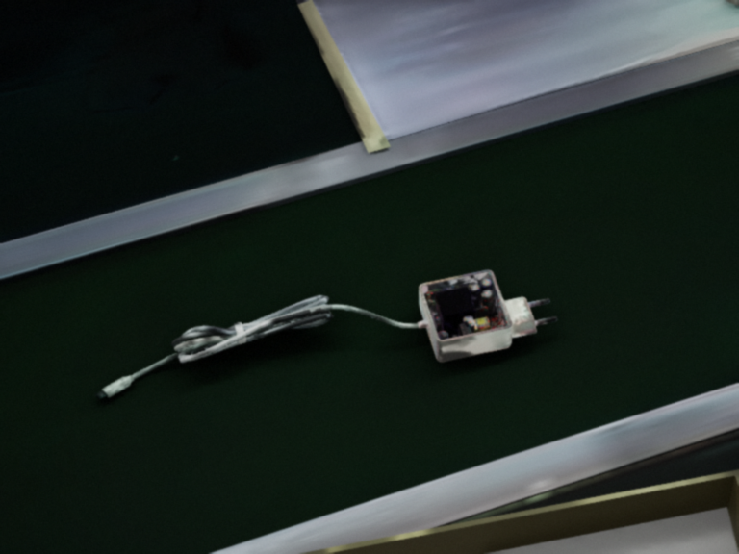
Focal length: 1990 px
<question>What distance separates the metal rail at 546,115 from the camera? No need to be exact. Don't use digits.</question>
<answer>One hundred sixty-seven centimetres</answer>
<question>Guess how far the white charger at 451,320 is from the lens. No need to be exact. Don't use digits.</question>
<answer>One hundred fifty-one centimetres</answer>
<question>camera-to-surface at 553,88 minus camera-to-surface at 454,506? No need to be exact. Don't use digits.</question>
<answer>Twenty-six centimetres</answer>
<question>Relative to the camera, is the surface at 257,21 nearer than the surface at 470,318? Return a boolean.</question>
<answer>False</answer>
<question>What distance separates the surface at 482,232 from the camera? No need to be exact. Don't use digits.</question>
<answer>One hundred fifty-nine centimetres</answer>
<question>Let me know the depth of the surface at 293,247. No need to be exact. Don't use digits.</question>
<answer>One hundred fifty-nine centimetres</answer>
